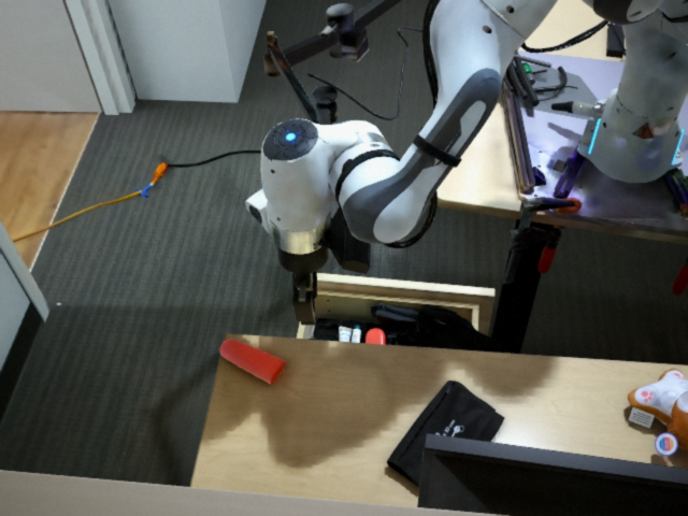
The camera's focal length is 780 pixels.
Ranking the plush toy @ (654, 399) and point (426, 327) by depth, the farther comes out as point (426, 327).
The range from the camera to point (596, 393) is 1.20 meters.
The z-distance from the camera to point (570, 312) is 2.22 meters.
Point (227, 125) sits 2.77 meters from the camera.
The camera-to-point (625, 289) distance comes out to 2.26 meters.
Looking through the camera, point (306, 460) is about 1.15 meters away.
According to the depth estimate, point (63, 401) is 2.09 meters from the camera.
